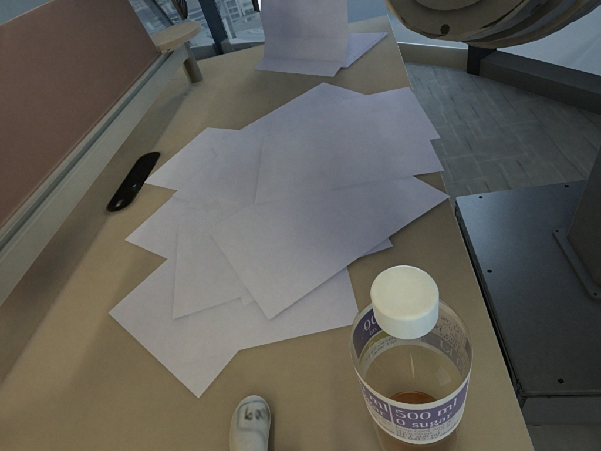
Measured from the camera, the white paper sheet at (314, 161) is 63 cm away.
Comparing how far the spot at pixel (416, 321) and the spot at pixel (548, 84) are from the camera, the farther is the spot at pixel (548, 84).
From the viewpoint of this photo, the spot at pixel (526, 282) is 75 cm away.
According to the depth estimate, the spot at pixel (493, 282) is 77 cm from the camera.
